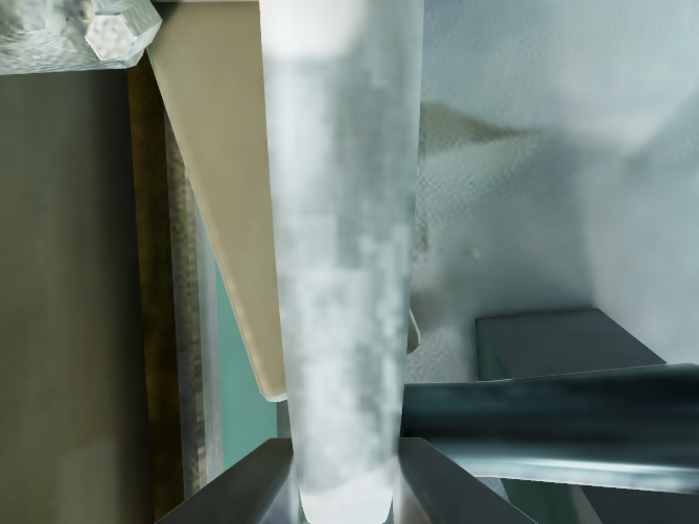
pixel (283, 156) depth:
0.069 m.
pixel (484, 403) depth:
0.151 m.
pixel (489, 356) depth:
0.787 m.
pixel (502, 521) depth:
0.078 m.
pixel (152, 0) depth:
0.178 m.
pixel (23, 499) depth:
0.219 m.
